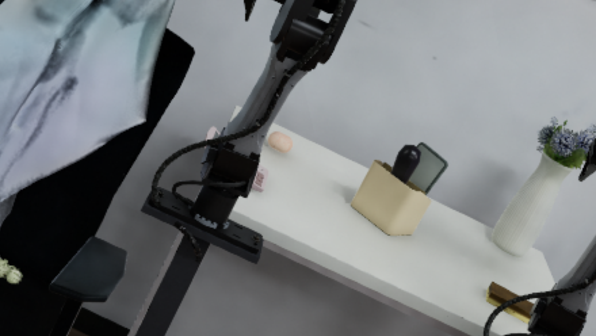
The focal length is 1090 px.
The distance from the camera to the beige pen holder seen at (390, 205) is 2.2 m.
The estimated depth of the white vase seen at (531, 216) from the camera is 2.4 m.
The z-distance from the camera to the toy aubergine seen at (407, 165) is 2.2 m.
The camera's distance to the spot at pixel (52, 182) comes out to 2.1 m.
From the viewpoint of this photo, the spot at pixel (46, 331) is 1.9 m away.
